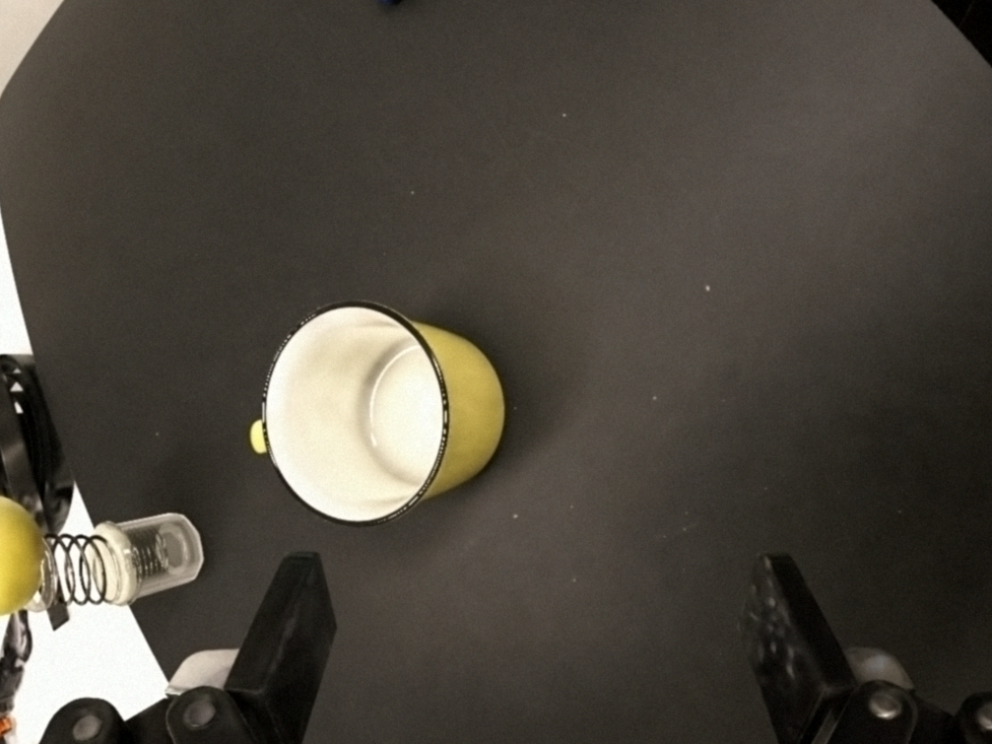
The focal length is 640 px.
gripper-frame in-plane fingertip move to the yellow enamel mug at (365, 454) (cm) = left 8.7; down 8.2
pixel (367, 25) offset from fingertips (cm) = left 10.2; up 15.5; forward 32.2
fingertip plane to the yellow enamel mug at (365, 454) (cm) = 18.3
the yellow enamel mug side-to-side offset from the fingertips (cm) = left 8.7
